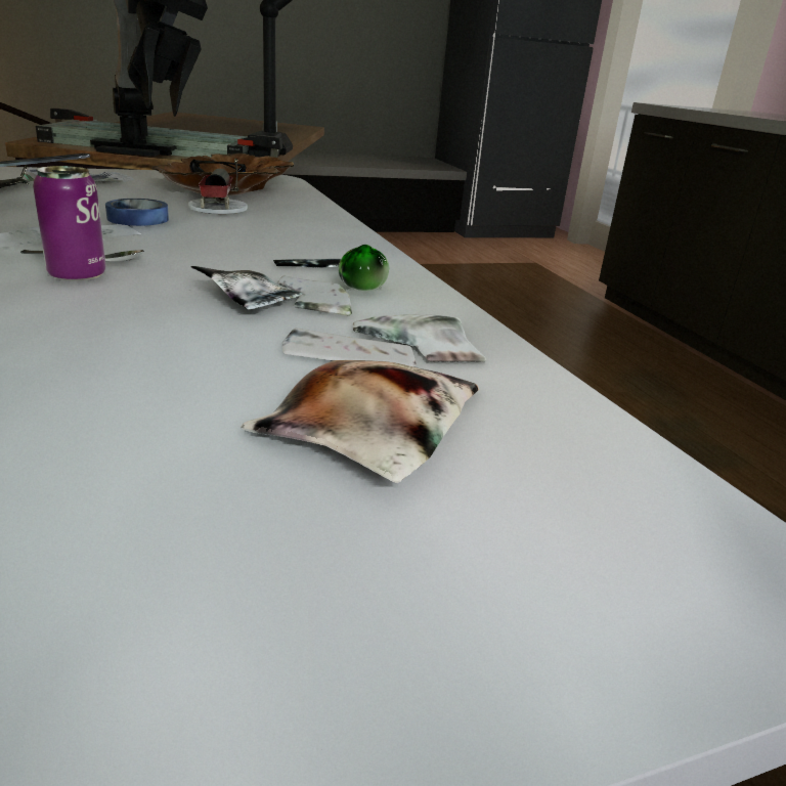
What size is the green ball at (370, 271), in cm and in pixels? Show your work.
True size: about 6.2 cm
Opposite edges: (341, 257), (386, 280)
Apparent size = sqrt((386 - 341)^2 + (280 - 257)^2) = 51 px
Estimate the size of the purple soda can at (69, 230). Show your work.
True size: about 13.5 cm
Opposite edges: (62, 166), (76, 281)
Apparent size = sqrt((76 - 62)^2 + (281 - 166)^2) = 116 px
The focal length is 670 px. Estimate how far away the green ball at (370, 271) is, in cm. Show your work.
Depth = focal length * true size / apparent size = 670 * 6.2 / 51 = 81.5 cm
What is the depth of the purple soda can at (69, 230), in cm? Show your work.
Depth = focal length * true size / apparent size = 670 * 13.5 / 116 = 78.0 cm
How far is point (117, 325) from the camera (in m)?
0.677
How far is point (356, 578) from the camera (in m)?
0.374
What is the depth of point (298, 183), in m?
1.505
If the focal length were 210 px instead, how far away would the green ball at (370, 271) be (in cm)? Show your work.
Depth = focal length * true size / apparent size = 210 * 6.2 / 51 = 25.5 cm
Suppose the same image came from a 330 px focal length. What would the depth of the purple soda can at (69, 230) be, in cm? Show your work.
Depth = focal length * true size / apparent size = 330 * 13.5 / 116 = 38.4 cm
